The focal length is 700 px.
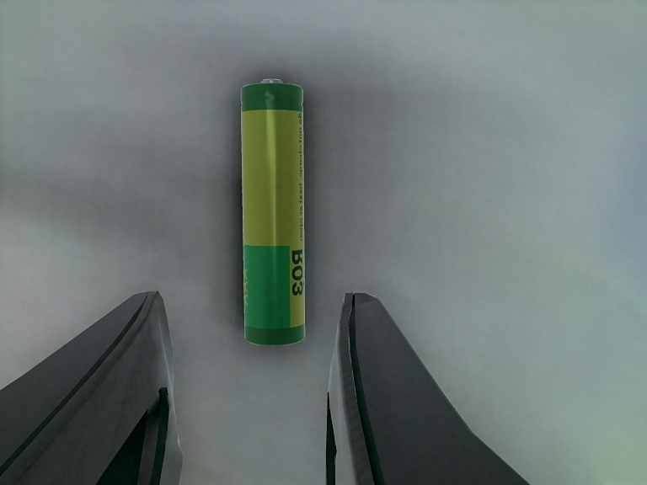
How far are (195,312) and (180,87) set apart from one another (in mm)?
39

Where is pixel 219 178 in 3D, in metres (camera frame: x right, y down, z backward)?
(-0.018, -0.011, -0.122)

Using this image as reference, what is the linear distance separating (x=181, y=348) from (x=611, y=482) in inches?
3.23

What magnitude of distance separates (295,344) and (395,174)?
3.5cm

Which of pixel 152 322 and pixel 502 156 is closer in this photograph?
pixel 152 322

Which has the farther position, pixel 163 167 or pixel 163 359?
pixel 163 167

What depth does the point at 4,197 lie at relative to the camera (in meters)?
0.121

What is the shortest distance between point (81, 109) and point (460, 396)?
0.084 metres

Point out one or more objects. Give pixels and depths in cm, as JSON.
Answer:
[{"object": "yellow-green battery", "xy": [285, 295], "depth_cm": 11.4}]

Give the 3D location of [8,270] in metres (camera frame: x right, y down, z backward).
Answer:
(-0.055, 0.005, -0.122)

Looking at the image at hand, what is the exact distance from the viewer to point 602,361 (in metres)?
0.127

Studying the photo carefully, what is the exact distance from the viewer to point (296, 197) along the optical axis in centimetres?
11.4

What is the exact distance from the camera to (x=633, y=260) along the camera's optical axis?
12.5 cm

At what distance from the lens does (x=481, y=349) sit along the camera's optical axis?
0.126 m

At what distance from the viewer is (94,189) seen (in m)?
0.122

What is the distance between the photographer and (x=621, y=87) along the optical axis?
12.3 centimetres

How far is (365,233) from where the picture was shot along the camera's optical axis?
0.124 m
